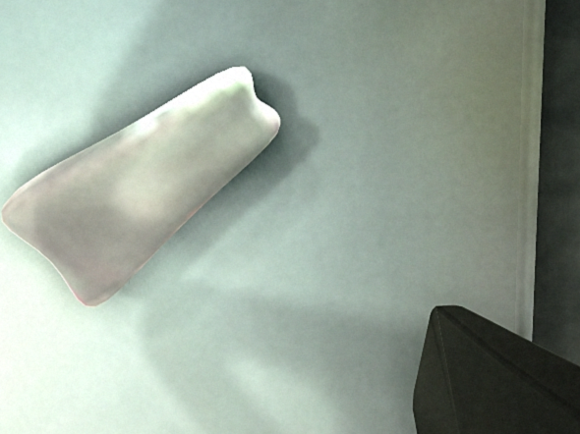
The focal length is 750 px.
How far are the pincers' tips from point (168, 101) (centimetres)? -> 3.9
